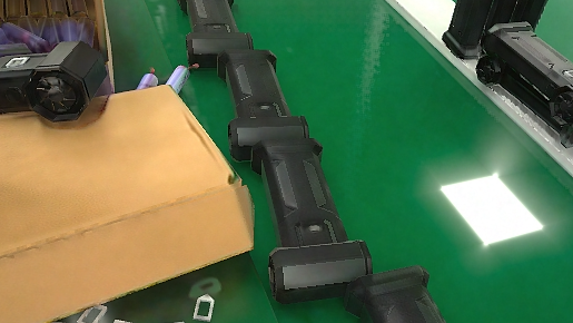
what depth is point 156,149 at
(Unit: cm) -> Point 156,149 has a depth from the camera of 38.4 cm.
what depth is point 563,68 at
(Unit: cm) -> Point 563,68 has a depth from the camera of 51.6 cm.
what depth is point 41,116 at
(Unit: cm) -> Point 41,116 has a depth from the camera of 40.3 cm.
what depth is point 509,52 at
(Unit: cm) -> Point 509,52 has a depth from the camera of 55.9 cm.
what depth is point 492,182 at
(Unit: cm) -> Point 492,182 has a depth from the camera of 49.7 cm.
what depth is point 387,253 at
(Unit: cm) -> Point 387,253 has a depth from the camera of 41.6 cm.
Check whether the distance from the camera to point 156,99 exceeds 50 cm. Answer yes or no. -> no
